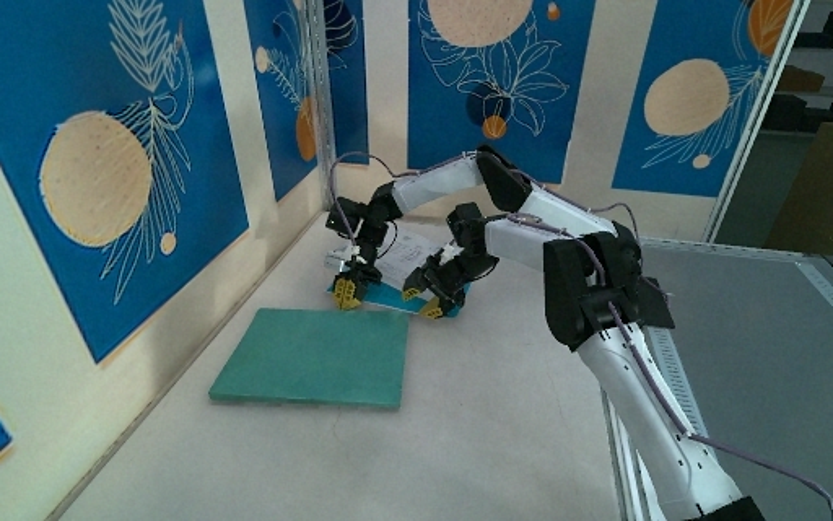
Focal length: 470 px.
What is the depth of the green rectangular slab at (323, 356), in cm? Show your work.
Actual span ≈ 30.9 cm
Opposite edges: (232, 353), (404, 359)
Apparent span = sqrt((404 - 232)^2 + (359 - 353)^2) = 172 px
Distance from the camera = focal length * actual span / apparent span = 470 * 30.9 / 172 = 84.4 cm
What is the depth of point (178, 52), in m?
0.730
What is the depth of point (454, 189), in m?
0.902
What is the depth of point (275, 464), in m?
0.665
